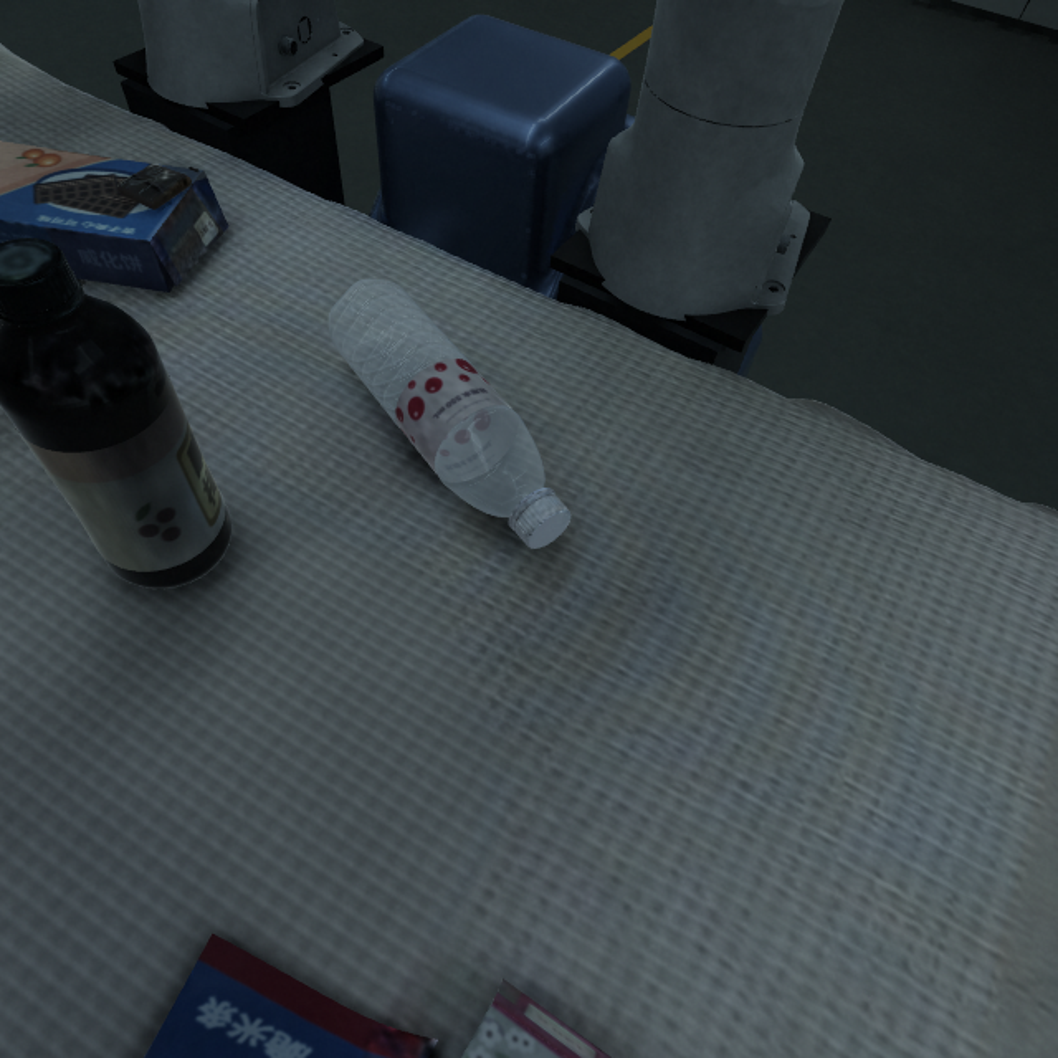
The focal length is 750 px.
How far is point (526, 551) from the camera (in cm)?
44.8
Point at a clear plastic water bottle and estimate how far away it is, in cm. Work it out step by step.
Location: (405, 349)
Endpoints: (400, 429), (472, 363)
Size in the image = sqrt((472 - 400)^2 + (429 - 363)^2) = 98 px
True size: about 6.0 cm
Depth = focal length * true size / size in the image = 750 * 6.0 / 98 = 45.9 cm
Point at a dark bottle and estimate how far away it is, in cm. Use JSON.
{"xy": [108, 424], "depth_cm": 31.1}
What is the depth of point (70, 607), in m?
0.404
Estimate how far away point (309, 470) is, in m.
0.471
